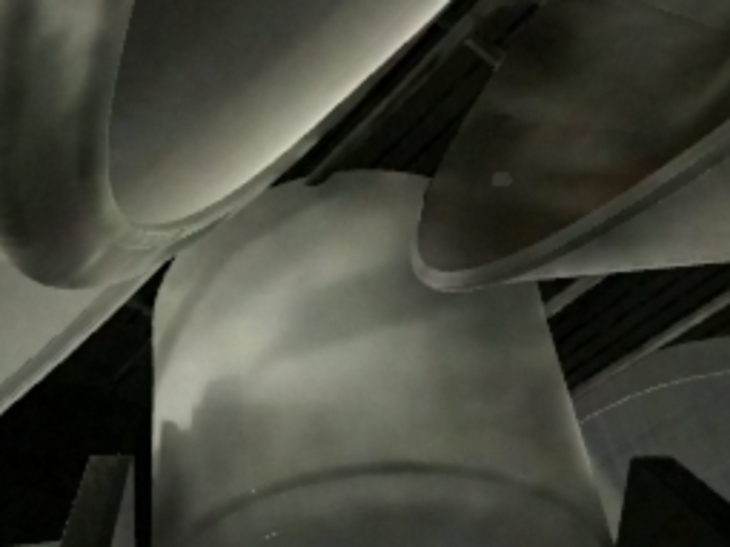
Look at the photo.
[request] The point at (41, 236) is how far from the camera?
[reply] approx. 0.066 m
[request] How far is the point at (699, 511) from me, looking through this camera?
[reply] approx. 0.141 m
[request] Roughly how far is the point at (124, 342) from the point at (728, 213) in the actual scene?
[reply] approx. 0.228 m
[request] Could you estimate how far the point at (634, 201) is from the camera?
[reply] approx. 0.075 m
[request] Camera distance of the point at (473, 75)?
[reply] approx. 0.239 m
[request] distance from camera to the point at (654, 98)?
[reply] approx. 0.156 m
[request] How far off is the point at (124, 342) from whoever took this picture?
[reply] approx. 0.282 m
